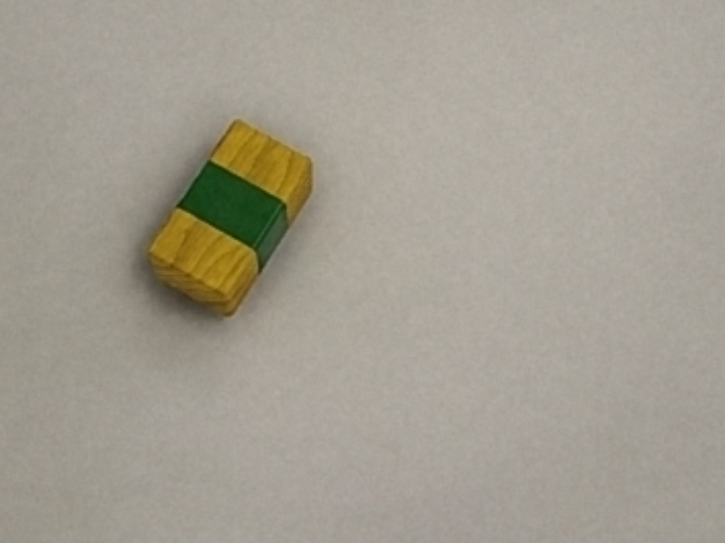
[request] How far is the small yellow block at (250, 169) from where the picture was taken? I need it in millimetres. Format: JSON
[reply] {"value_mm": 319}
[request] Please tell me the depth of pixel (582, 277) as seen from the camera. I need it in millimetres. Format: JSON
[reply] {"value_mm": 337}
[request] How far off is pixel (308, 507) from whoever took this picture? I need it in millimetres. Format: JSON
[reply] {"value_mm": 313}
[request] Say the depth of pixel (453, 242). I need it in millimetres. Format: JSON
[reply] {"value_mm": 338}
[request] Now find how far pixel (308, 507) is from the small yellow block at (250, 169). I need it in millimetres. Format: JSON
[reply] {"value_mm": 92}
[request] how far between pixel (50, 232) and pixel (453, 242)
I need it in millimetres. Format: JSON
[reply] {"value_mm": 114}
